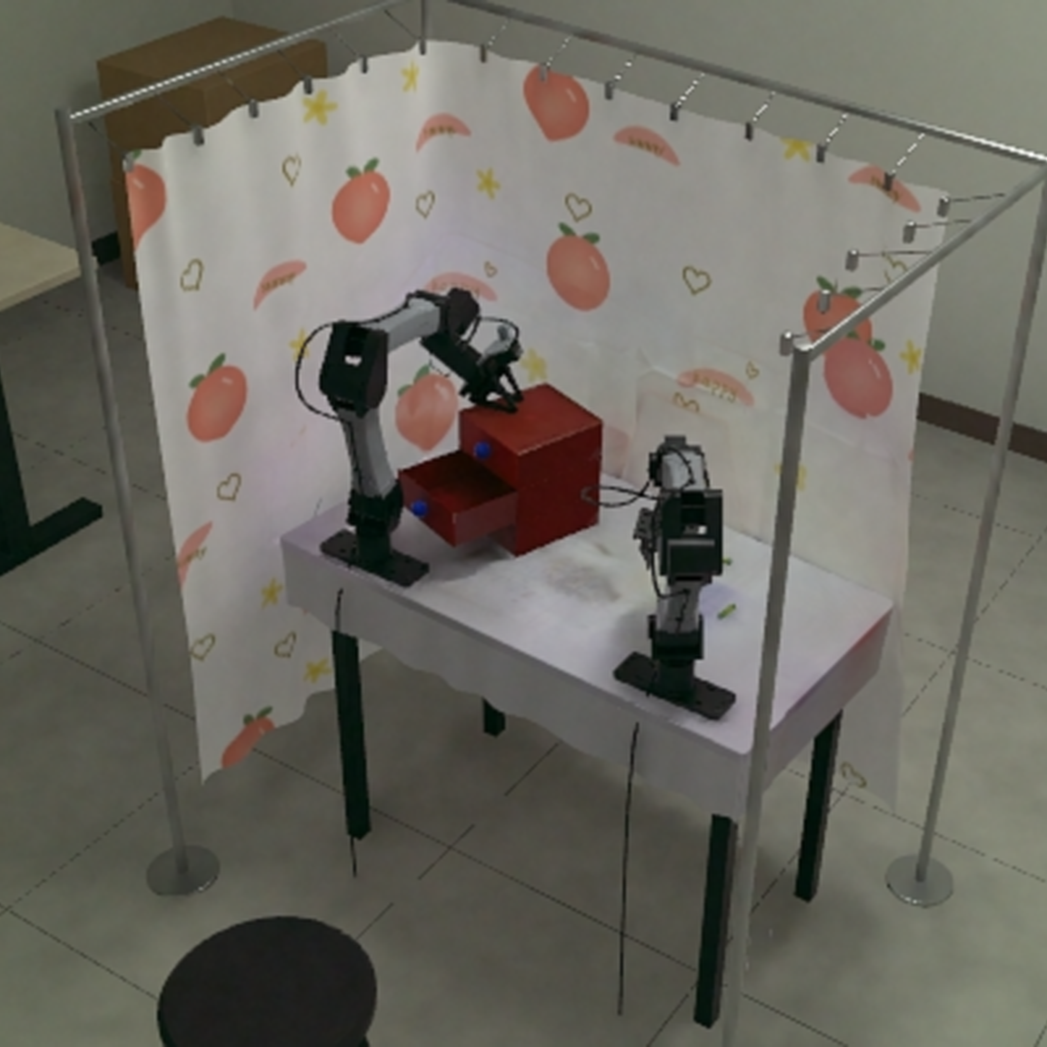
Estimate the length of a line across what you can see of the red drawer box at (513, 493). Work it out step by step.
Real size ≈ 26.9 cm
Edge pixels: (485, 408), (532, 552)
Size in pixels = √((532 − 485)² + (552 − 408)²) = 151 px
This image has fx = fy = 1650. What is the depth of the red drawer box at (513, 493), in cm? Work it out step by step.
Depth = focal length × real size / size in pixels = 1650 × 26.9 / 151 = 293.9 cm
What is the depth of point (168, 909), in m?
3.20
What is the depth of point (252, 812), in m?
3.43
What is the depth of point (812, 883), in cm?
328.6
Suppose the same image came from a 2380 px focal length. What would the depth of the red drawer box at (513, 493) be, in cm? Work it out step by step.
Depth = focal length × real size / size in pixels = 2380 × 26.9 / 151 = 424.0 cm
